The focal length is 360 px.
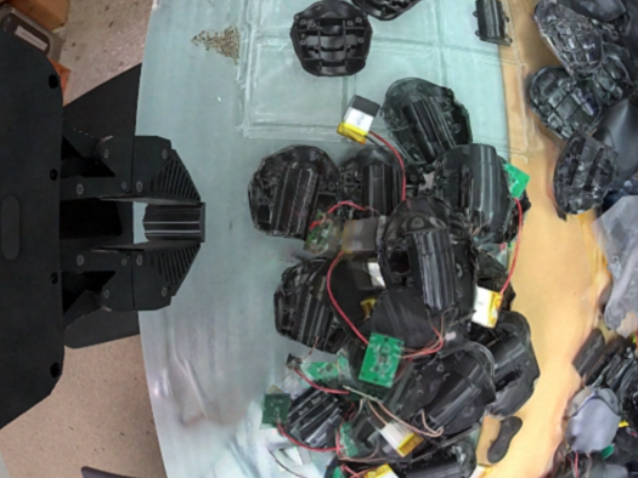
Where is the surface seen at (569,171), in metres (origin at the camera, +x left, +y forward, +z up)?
(-0.181, 0.210, 0.048)

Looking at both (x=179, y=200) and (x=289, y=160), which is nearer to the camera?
(x=179, y=200)

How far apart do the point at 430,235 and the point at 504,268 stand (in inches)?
3.72

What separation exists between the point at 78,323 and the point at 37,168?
818mm

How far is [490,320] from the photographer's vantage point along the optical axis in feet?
0.59

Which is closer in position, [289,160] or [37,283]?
[37,283]

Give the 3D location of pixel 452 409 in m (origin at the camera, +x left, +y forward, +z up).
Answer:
(-0.070, 0.162, -0.088)

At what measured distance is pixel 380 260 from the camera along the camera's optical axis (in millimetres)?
172

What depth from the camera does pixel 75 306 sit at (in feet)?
0.31

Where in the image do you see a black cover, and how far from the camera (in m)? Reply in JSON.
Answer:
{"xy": [168, 223], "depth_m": 0.193}

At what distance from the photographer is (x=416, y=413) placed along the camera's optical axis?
0.565 feet

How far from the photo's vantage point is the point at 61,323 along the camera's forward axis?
69 mm

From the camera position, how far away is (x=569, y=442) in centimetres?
21.6

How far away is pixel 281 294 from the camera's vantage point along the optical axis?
22.1 cm

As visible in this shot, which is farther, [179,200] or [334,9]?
[334,9]

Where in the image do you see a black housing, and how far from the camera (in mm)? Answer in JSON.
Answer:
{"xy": [581, 52], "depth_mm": 187}

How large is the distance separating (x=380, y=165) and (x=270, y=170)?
0.07 m

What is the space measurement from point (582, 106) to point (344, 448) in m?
0.29

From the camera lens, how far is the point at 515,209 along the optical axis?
0.678 feet
